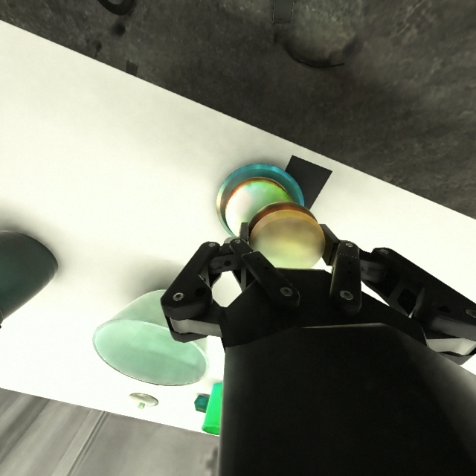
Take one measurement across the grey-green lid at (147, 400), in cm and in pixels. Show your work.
Real span ~ 9.0 cm
Opposite edges: (130, 400), (158, 400)
Apparent span = 158 - 130 = 28 px
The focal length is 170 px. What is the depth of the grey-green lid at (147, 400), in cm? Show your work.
Distance from the camera = focal length * real span / apparent span = 170 * 9.0 / 28 = 54.6 cm
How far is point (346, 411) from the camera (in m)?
0.030
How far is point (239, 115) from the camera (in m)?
0.814
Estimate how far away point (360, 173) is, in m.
0.181
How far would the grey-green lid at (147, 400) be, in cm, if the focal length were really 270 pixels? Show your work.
Distance from the camera = focal length * real span / apparent span = 270 * 9.0 / 28 = 86.8 cm
